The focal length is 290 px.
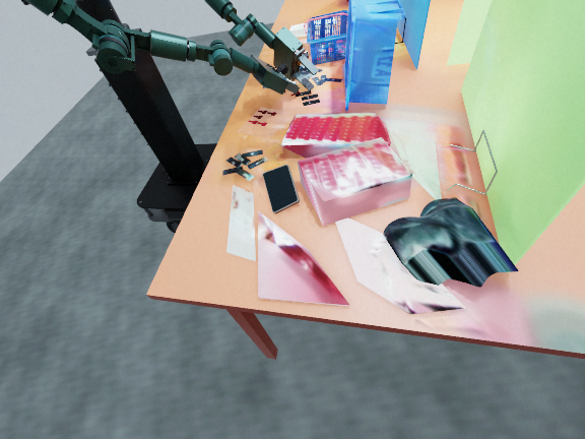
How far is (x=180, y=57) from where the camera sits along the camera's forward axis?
75.5 cm

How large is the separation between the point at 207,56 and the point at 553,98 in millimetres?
757

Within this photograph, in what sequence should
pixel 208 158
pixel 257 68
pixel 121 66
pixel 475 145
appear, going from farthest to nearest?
1. pixel 208 158
2. pixel 257 68
3. pixel 475 145
4. pixel 121 66

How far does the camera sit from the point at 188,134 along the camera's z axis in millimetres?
1297

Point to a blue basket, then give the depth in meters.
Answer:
(323,27), 1.253 meters

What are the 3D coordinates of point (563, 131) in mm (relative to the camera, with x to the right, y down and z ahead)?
(377, -123, 437)

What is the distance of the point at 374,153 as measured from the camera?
721 mm

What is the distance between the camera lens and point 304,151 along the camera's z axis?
32.55 inches

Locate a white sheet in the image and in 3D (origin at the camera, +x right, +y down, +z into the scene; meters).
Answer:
(367, 260), at (0.151, 0.085, 0.611)

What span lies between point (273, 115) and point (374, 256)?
620mm

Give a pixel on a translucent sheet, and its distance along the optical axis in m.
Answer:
[407, 143], 0.812 m

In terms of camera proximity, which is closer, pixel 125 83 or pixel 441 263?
pixel 441 263

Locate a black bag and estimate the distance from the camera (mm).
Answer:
[440, 234], 567 mm

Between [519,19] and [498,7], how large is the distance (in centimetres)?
14.7

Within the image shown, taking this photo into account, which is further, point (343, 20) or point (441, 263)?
point (343, 20)

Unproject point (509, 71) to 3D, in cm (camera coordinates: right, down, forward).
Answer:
(43.0, -29.6, 61.5)

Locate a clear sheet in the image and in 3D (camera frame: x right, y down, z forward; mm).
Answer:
(250, 128), at (-145, -306, 962)

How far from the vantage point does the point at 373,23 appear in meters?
0.751

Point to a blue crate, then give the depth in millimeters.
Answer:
[368,74], 852 millimeters

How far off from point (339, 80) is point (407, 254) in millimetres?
752

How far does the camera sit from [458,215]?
58.7cm

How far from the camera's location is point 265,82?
0.888 metres

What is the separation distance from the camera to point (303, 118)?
0.908 meters
